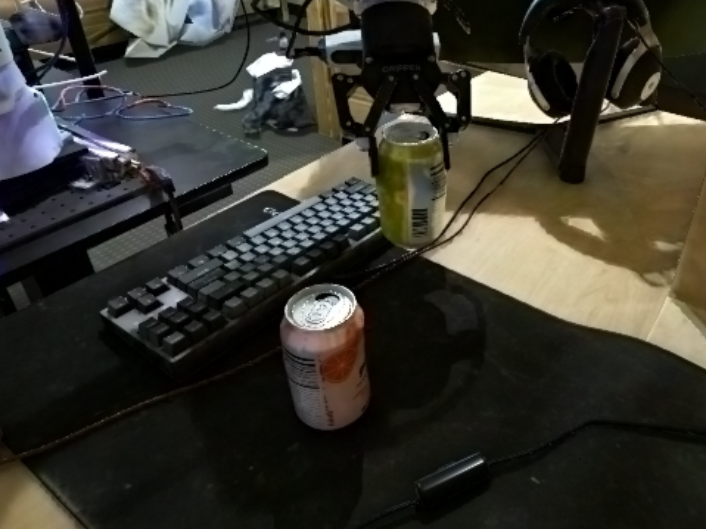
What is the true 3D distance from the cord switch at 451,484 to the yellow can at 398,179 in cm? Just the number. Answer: 27.4
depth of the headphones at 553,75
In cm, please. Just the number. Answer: 73.7
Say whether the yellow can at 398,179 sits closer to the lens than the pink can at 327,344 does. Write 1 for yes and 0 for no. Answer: 0
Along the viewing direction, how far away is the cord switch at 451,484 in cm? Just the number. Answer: 45.0
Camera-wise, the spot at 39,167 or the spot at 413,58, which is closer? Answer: spot at 413,58
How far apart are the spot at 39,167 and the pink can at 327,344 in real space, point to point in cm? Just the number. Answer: 63.6
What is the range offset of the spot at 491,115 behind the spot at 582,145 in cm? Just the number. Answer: 27.5
